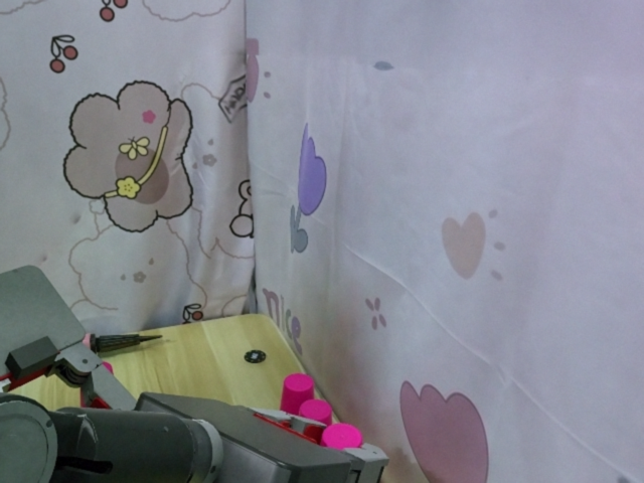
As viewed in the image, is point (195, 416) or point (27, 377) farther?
point (27, 377)

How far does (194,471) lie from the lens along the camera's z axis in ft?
1.148

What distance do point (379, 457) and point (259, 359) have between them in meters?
0.500

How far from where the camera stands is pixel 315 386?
3.098 feet

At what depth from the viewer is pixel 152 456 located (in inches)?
12.24

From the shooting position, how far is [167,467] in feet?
1.055

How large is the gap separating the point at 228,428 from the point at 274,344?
2.144 ft

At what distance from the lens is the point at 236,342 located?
3.467 feet

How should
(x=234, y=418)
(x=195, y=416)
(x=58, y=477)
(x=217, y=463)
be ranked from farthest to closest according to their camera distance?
(x=234, y=418), (x=195, y=416), (x=217, y=463), (x=58, y=477)

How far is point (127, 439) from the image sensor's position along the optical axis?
11.75 inches

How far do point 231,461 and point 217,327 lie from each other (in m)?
0.744

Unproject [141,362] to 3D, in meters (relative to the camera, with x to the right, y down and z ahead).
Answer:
(-0.313, 0.210, 0.983)

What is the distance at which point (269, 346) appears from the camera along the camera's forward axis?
1.050 m

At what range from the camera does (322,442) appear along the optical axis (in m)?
0.600

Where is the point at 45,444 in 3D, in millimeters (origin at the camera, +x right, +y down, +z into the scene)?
(-131, 96, 270)

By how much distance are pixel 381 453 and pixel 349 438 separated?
4.5 centimetres

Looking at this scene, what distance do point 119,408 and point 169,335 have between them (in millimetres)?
464

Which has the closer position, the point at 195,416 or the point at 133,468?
the point at 133,468

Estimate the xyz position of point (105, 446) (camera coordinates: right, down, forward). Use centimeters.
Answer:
(-10.8, 10.2, 28.3)

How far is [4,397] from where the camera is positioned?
25.3 cm

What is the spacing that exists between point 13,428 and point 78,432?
0.036 meters

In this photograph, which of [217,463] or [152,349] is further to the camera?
[152,349]

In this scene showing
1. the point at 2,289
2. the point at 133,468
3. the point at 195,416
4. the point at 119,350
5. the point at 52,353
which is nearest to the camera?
the point at 133,468
